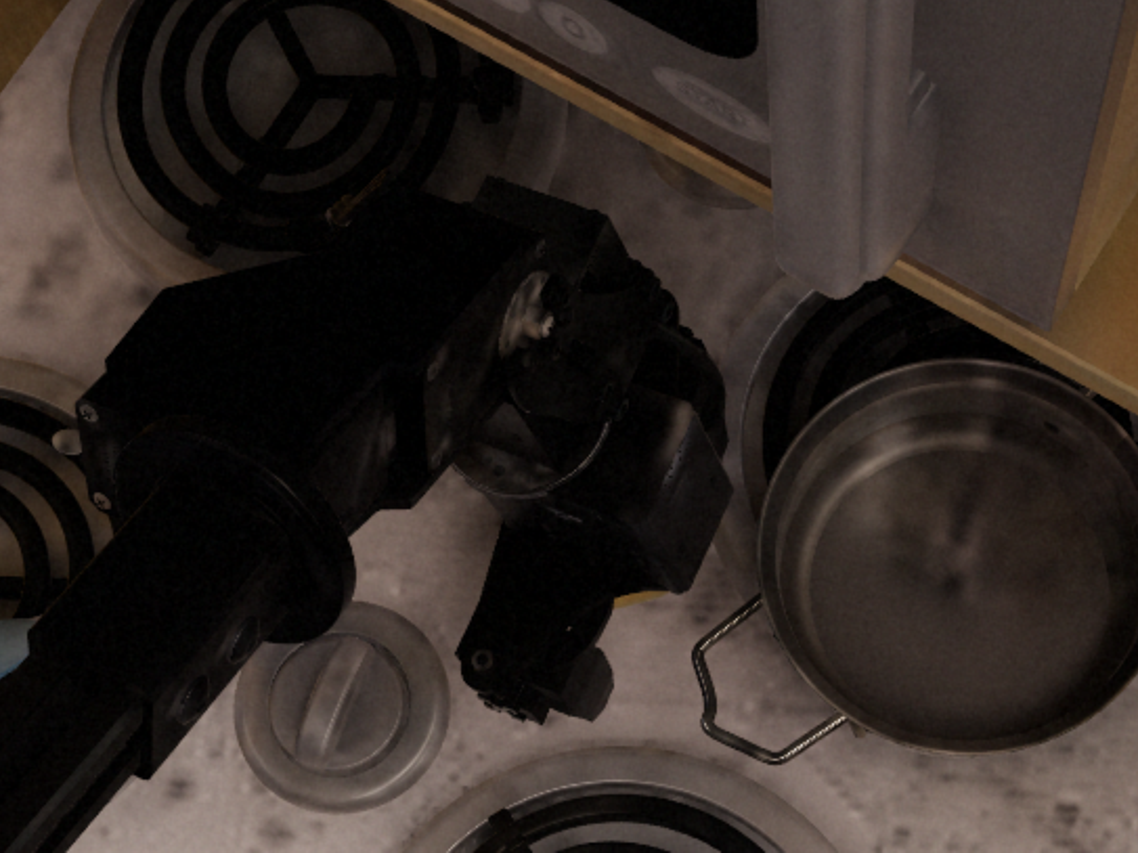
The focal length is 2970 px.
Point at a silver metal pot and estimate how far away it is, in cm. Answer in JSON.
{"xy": [1042, 537], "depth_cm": 73.0}
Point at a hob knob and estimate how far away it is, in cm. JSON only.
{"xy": [334, 688], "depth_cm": 73.0}
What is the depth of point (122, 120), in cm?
79.2
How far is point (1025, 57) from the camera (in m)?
0.43
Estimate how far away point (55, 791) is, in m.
0.47
